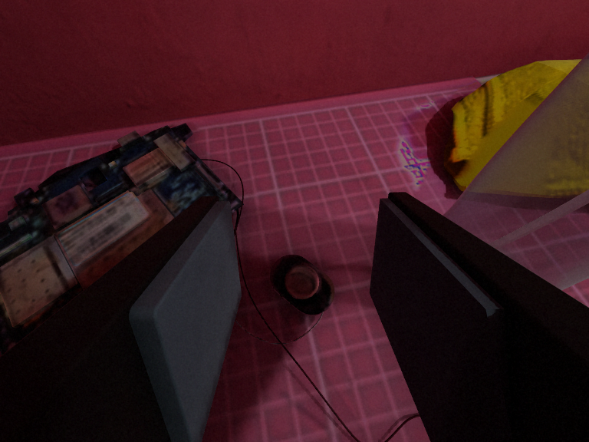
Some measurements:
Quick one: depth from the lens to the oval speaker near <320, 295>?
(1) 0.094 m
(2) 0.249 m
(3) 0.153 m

1

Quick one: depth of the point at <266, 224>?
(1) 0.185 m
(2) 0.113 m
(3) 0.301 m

2

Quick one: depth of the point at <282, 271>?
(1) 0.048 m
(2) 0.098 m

2

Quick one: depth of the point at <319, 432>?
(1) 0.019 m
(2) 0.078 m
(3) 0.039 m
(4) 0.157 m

2

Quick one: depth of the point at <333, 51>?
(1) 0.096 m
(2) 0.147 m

2

